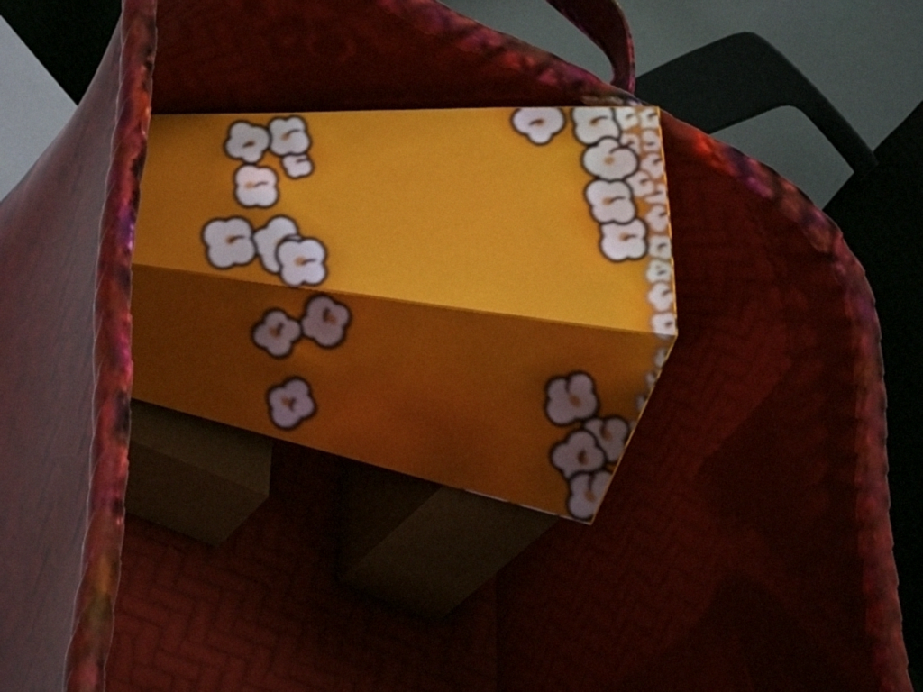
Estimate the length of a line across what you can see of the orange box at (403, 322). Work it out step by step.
Real span: about 11.3 cm
Opposite edges: (403, 109), (403, 473)
Span in the image = 473 - 109 = 364 px
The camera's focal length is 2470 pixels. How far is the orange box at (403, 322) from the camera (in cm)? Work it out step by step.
Distance = focal length * real span / span in the image = 2470 * 11.3 / 364 = 76.7 cm
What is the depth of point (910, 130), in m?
1.33
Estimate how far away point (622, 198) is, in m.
0.75
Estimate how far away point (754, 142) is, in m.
1.60
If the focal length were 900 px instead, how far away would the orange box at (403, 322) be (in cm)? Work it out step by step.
Distance = focal length * real span / span in the image = 900 * 11.3 / 364 = 27.9 cm
